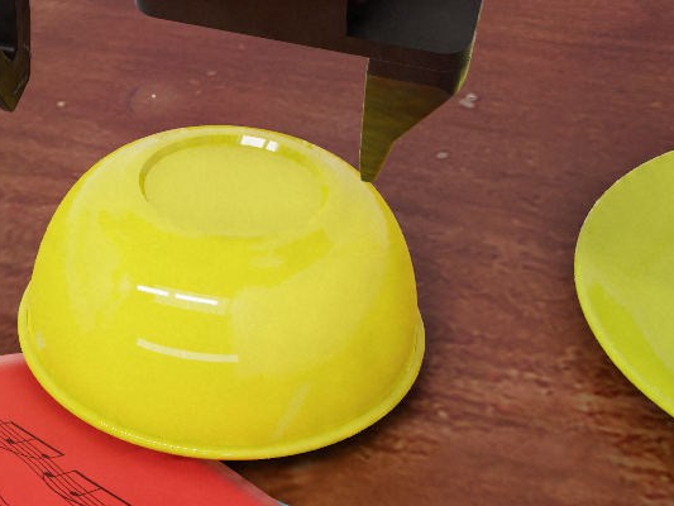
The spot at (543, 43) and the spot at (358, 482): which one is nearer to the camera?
the spot at (358, 482)
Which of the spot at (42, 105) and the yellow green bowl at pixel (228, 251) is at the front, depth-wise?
the yellow green bowl at pixel (228, 251)
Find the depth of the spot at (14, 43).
around 37.6 centimeters
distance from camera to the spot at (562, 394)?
around 40.9 centimeters
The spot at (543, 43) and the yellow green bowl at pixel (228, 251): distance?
around 23.0 centimeters
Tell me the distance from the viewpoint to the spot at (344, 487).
around 38.2 centimeters
